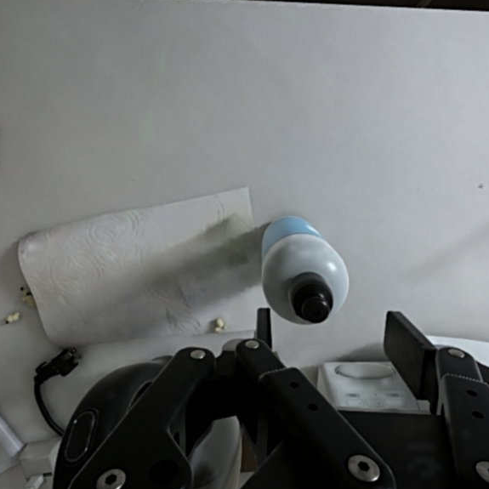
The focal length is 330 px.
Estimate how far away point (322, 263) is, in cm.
22.4
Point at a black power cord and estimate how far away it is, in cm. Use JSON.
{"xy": [43, 372], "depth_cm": 41.5}
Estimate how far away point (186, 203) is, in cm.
39.4
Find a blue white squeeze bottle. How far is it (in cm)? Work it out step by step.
Pixel: (282, 246)
Opposite edges: (262, 270), (346, 270)
Size in pixels = 346 - 262 = 84 px
Real size ≈ 6.0 cm
Distance from the camera = focal length × real size / size in pixels = 330 × 6.0 / 84 = 23.6 cm
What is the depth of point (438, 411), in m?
0.099
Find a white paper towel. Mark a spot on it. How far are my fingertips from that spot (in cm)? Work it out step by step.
Where the fingertips would meet: at (326, 324), depth ≈ 16.7 cm
White paper towel: at (81, 302), depth ≈ 40.6 cm
Forward = object depth - fingertip depth = 40.6 - 16.7 = 23.9 cm
Right of the fingertips ≈ -24.8 cm
Down from the fingertips ≈ 4.3 cm
Distance = √(forward² + right² + down²) = √(23.9² + (-24.8)² + 4.3²) = 34.7 cm
